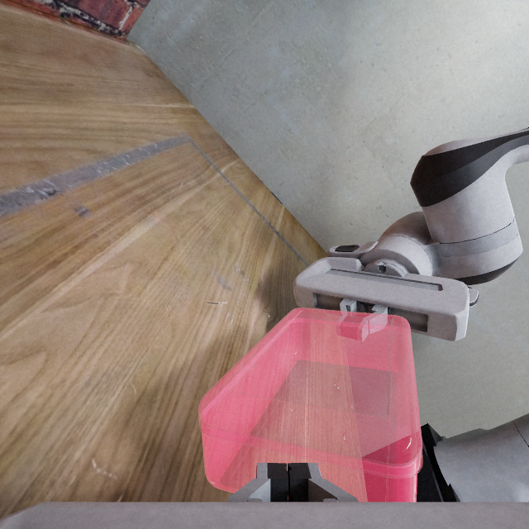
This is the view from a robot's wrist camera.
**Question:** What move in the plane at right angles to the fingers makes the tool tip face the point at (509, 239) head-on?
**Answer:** Approximately 11.1 inches to the right and 5.9 inches up.

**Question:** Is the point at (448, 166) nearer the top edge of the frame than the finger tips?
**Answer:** Yes.

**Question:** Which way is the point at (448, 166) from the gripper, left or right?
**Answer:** Right for the point at (448, 166).

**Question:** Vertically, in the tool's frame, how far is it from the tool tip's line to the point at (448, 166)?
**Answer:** Should be 9.1 inches up.

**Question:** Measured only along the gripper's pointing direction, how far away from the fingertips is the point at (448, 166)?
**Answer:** 8.5 inches more.

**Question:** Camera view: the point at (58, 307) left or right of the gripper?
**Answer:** Left, no doubt.

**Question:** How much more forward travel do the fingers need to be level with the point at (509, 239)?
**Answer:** 9.3 inches forward.

